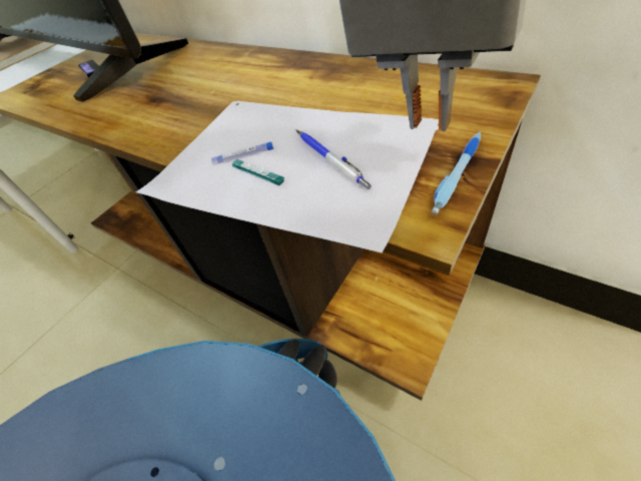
The green lead refill tube at [246, 167] is further than the light blue mechanical pencil at [448, 182] by how much in mm?
70 millimetres
Calculate the distance from the light blue mechanical pencil at [448, 182] to the spot at [181, 29]. (Unit: mm)
713 millimetres
Next, the distance between the spot at [271, 254] and the green lead refill tube at [246, 167]. (Unit: mm)
120 millimetres
From the camera's point of view, is the spot at [269, 401] more than 200 millimetres away? Answer yes or no.
yes
Need depth of the spot at [271, 254] from the camera. (Unit: mm)
471 millimetres
Tell me the distance from the viewpoint to the spot at [169, 86]. (Unit: mm)
609 millimetres
From the camera, how far is the spot at [491, 92] in mm?
453 millimetres
Give me the range from the camera to the spot at [604, 40]. (Unit: mm)
410 millimetres
